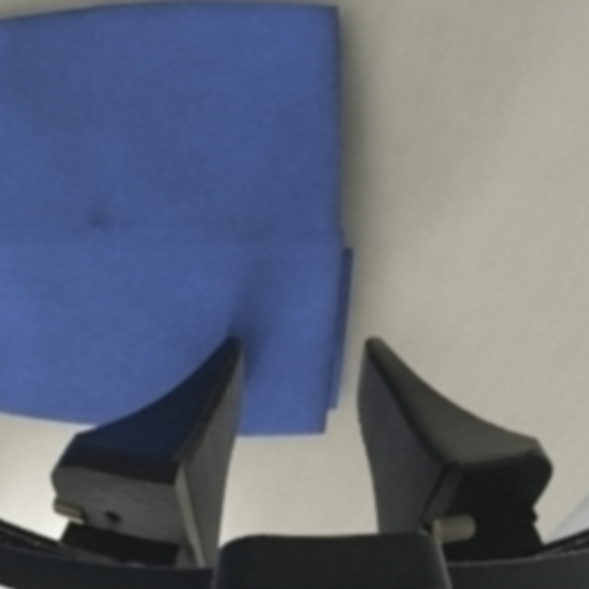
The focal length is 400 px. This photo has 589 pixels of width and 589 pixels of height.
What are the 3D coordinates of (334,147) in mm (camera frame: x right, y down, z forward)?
(11, -41, 107)

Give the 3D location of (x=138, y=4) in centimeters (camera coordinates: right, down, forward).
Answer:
(-4.8, -8.7, 9.4)

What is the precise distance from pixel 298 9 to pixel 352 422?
16.4 cm

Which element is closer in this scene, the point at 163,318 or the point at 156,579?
the point at 156,579

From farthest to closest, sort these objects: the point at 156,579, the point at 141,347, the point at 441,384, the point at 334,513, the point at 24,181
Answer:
1. the point at 334,513
2. the point at 441,384
3. the point at 141,347
4. the point at 24,181
5. the point at 156,579

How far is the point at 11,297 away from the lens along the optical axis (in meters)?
0.108

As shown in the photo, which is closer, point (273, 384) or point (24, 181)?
point (24, 181)

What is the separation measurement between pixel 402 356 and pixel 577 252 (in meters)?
0.093

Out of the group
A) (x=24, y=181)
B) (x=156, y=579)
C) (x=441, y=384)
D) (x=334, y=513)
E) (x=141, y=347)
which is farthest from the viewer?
(x=334, y=513)

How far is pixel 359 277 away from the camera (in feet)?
0.476

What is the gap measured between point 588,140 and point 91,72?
0.613ft

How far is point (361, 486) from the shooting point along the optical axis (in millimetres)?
201

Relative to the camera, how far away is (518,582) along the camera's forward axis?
38 millimetres

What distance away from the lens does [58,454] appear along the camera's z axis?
0.179m

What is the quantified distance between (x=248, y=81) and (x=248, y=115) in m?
0.010

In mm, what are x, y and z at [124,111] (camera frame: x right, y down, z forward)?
(-49, -51, 99)

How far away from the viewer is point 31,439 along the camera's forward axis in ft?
0.571

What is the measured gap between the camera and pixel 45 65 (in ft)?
0.302

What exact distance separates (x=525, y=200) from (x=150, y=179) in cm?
13.5

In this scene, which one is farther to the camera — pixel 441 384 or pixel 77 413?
pixel 441 384

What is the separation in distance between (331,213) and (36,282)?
92 millimetres

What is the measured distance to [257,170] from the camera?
107 mm

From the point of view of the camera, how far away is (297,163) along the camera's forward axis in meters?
0.107
